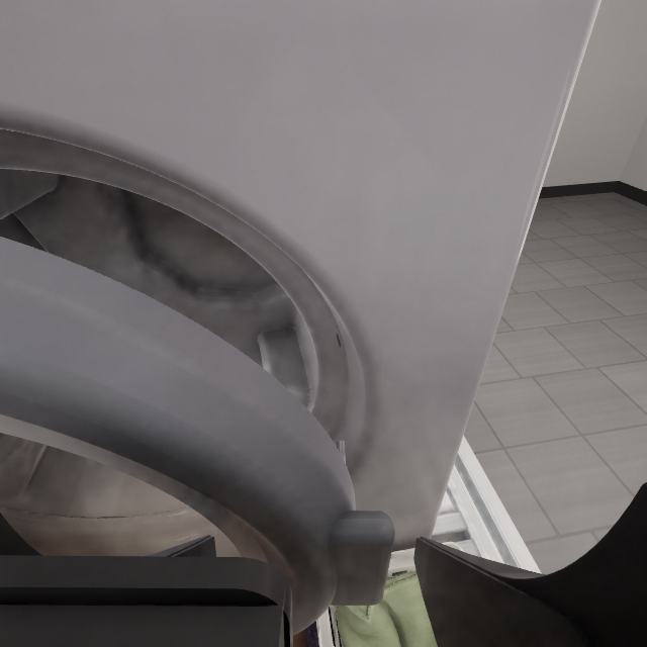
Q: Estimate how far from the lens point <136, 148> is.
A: Around 97 millimetres
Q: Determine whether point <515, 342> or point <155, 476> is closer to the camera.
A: Point <155, 476>
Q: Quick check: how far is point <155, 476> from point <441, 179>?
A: Around 114 millimetres
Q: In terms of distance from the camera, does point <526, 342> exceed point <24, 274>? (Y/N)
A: Y
